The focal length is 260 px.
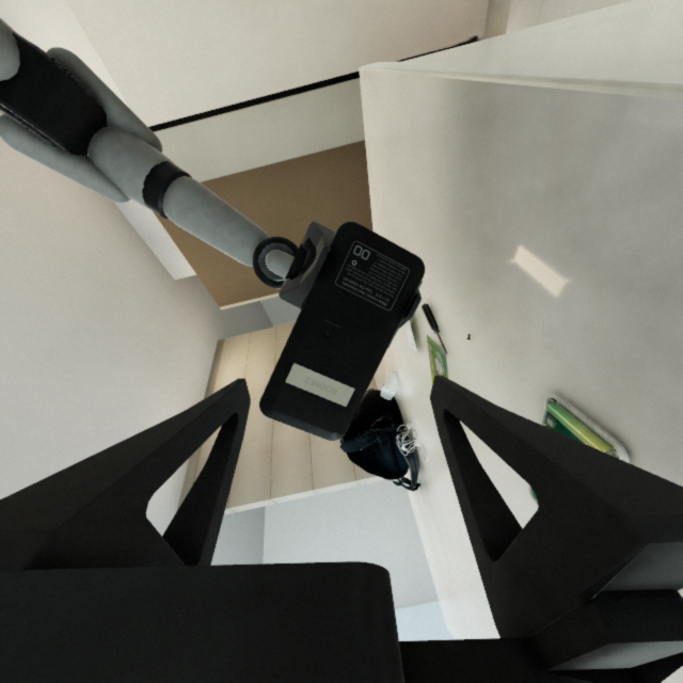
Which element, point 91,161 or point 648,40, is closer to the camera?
point 648,40

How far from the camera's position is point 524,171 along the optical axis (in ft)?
0.558

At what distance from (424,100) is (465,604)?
1.036 meters

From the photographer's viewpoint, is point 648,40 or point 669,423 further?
point 648,40

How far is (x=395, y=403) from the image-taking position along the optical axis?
3.447 ft

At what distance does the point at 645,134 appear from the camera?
10.6 cm

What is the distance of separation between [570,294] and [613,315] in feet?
0.088

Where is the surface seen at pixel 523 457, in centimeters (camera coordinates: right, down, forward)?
(4.4, 2.8, 6.3)

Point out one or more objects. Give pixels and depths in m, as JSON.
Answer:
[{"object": "black rounded slab", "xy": [345, 302], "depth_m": 0.151}, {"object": "battery", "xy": [576, 425], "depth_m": 0.166}]

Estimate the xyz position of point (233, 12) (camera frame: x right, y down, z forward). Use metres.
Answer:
(-0.446, -1.356, 1.069)

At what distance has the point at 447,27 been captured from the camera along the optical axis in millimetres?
1186

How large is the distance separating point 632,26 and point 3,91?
24.03 inches

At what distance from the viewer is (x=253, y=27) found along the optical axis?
1104mm

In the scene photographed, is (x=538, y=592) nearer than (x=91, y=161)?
Yes

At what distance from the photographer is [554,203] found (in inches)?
6.07

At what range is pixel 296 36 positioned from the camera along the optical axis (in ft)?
3.742

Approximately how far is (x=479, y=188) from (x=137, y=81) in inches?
68.70

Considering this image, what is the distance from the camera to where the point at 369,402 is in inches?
42.41
